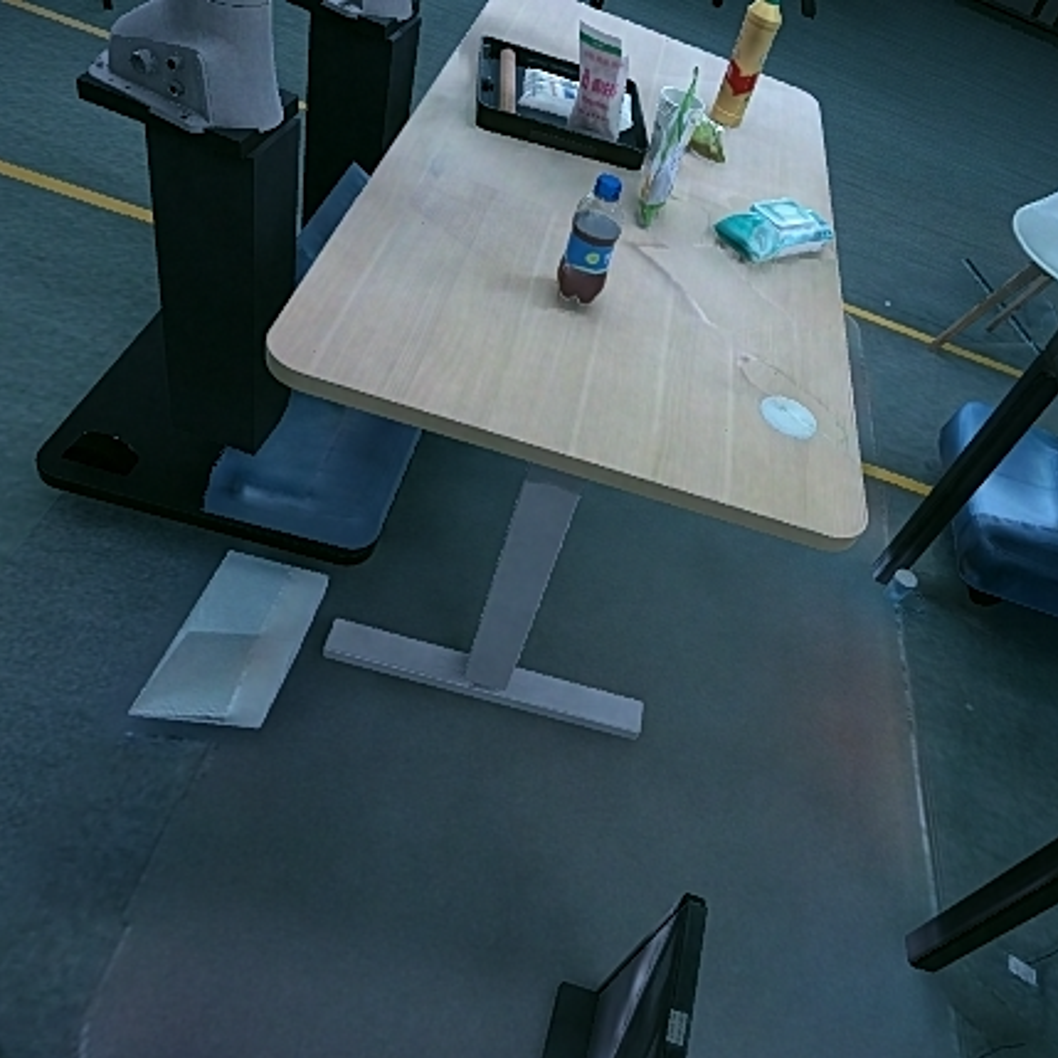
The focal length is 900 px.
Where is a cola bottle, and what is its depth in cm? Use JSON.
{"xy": [583, 279], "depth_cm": 111.6}
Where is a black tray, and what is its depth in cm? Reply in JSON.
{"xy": [630, 141], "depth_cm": 149.6}
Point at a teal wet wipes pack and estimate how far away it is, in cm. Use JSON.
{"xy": [763, 240], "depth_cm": 133.9}
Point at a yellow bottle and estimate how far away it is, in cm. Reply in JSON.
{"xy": [741, 62], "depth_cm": 159.7}
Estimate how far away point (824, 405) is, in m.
1.179
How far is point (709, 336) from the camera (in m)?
1.199
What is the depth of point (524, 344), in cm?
106.4
